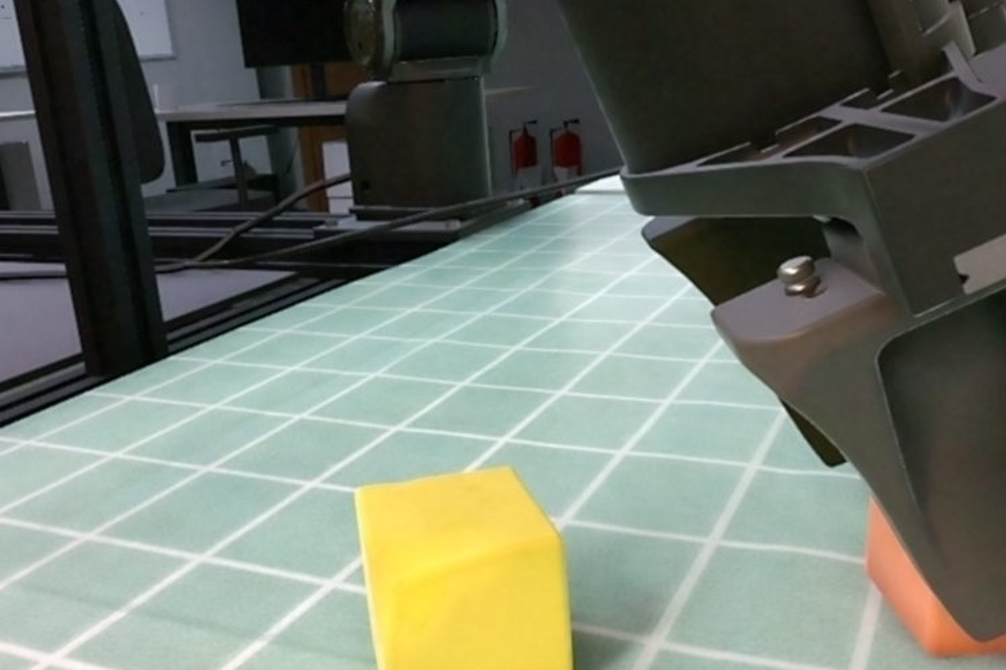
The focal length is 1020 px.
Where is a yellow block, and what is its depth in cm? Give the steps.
Position in the image: (446, 541)
Endpoints: (369, 610), (566, 582)
Size in pixels = √((566 − 369)² + (610 − 582)²) = 199 px
Physical size ≈ 3.6 cm
Distance = focal length × physical size ÷ size in pixels = 1020 × 3.6 ÷ 199 = 18.5 cm
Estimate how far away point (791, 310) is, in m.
0.138
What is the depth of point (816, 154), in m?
0.137
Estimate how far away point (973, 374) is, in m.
0.151
